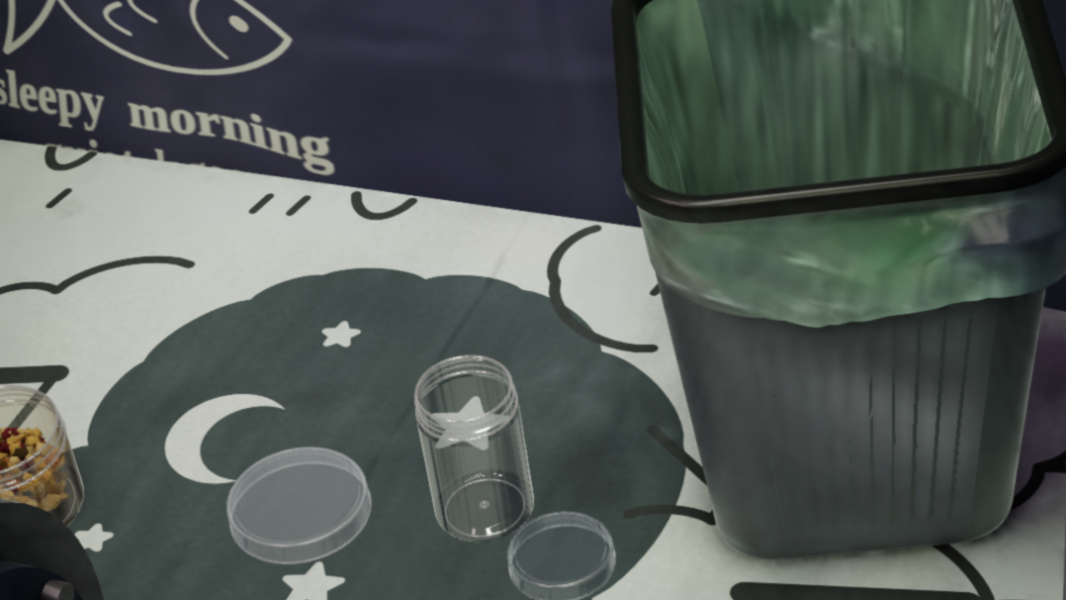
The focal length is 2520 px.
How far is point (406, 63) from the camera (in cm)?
166.1
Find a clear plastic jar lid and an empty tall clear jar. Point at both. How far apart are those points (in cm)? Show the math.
Clear plastic jar lid: at (324, 510), depth ≈ 148.0 cm
Empty tall clear jar: at (484, 417), depth ≈ 140.9 cm
Difference in the image plane ≈ 11.3 cm
Depth difference = 148.0 - 140.9 = 7.1 cm
Straight-line distance = √(difference in the image plane² + depth difference²) = √(11.3² + 7.1²) = 13.3 cm
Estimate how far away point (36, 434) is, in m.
1.52
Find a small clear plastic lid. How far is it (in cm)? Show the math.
Location: (554, 573)
Opposite edges: (508, 563), (615, 551)
Size in the image = √((615 - 508)² + (563 - 551)²) = 108 px
Real size ≈ 6.1 cm
Depth = focal length × real size / size in the image = 2520 × 6.1 / 108 = 142.3 cm
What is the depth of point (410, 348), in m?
1.61
